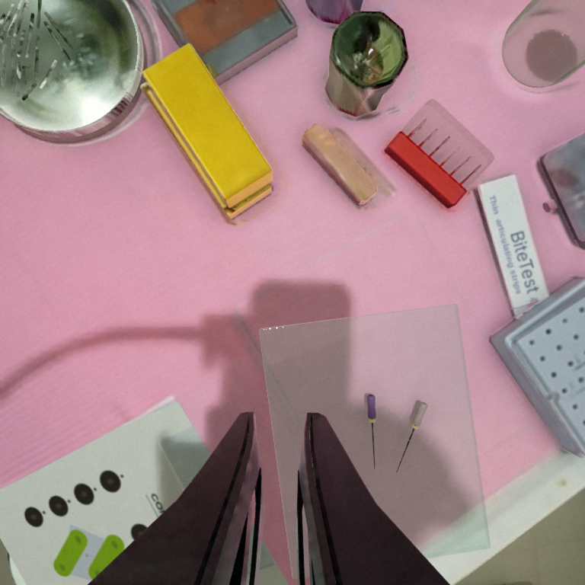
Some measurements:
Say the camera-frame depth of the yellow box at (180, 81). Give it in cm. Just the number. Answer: 16
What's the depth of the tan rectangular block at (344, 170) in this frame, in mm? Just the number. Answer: 179
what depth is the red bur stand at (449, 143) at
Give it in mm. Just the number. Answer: 183
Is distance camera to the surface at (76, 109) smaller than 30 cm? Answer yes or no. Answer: Yes.
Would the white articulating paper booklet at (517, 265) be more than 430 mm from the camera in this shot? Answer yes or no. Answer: No.
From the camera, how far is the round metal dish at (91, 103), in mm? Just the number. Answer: 180
